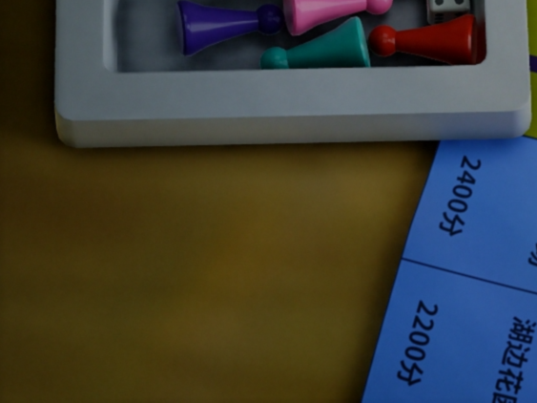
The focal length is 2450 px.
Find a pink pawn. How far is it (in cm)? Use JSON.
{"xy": [323, 1], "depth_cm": 59.0}
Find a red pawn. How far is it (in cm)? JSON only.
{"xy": [453, 50], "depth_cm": 58.5}
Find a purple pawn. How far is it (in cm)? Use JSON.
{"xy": [196, 27], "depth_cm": 58.6}
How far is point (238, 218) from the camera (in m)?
0.59
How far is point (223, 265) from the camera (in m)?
0.58
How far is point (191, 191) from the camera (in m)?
0.59
